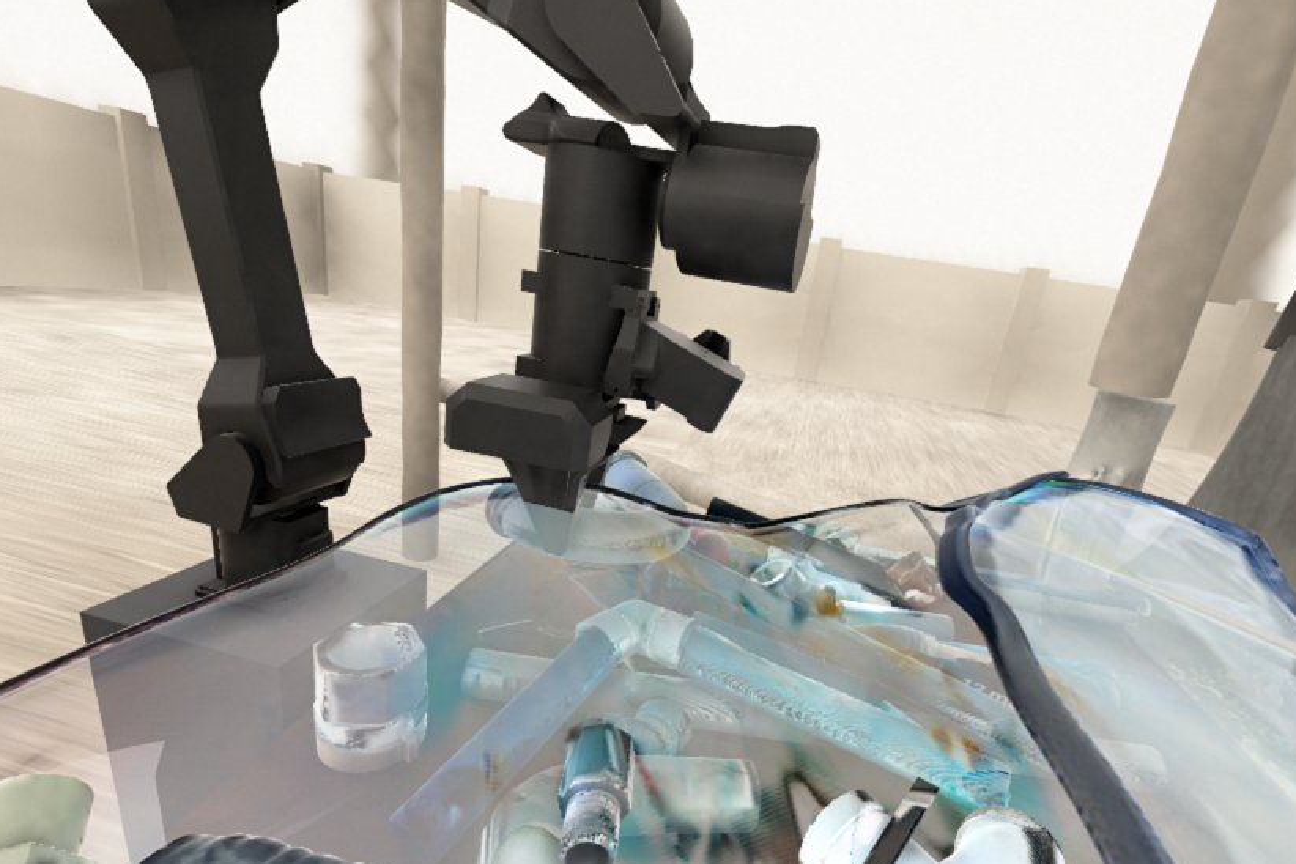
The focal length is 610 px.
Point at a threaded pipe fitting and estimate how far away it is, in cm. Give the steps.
Pixel: (585, 845)
Opposite edges: (557, 800), (631, 800)
Apparent size = 631 - 557 = 74 px
Actual size: about 2.8 cm
Distance = focal length * actual size / apparent size = 610 * 2.8 / 74 = 23.1 cm
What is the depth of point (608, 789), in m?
0.232
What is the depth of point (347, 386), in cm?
39.1
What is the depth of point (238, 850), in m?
0.206
